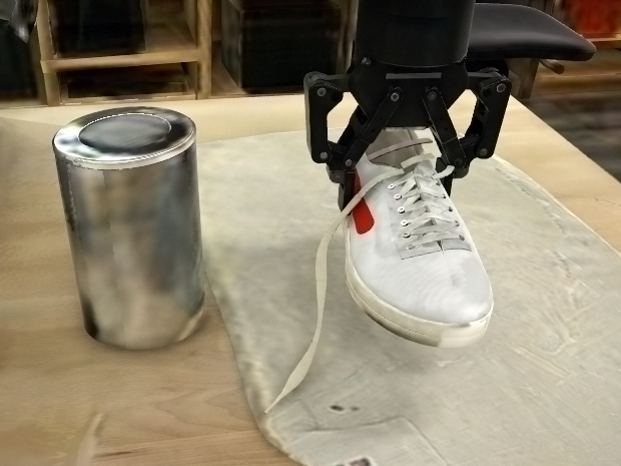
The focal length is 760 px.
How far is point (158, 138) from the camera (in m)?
0.501
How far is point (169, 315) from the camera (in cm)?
54.9
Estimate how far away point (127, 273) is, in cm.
52.1
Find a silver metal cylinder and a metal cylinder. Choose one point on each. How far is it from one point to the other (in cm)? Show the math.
Silver metal cylinder: at (137, 249), depth ≈ 51.1 cm
Metal cylinder: at (120, 146), depth ≈ 49.4 cm
Offset in the image plane ≈ 6.7 cm
Depth offset = 51.1 − 49.4 = 1.7 cm
Total distance = √(offset in the image plane² + depth offset²) = √(6.7² + 1.7²) = 6.9 cm
